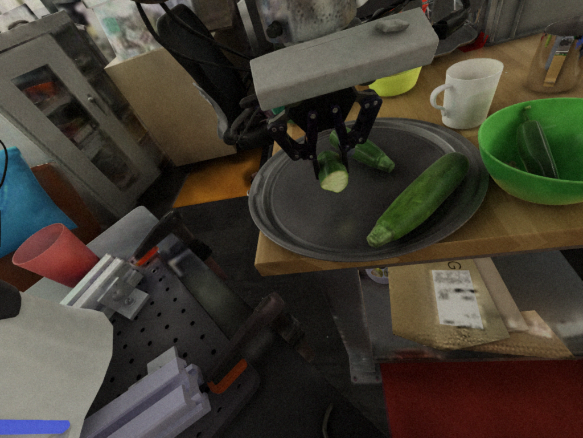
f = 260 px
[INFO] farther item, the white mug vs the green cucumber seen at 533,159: the white mug
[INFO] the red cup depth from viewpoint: 40.7 centimetres
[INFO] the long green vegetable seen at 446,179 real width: 4.4 centimetres
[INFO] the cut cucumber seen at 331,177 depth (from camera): 35.2 centimetres
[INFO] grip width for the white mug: 7.7 centimetres
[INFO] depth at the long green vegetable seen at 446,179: 33.0 centimetres
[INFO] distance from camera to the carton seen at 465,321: 68.0 centimetres
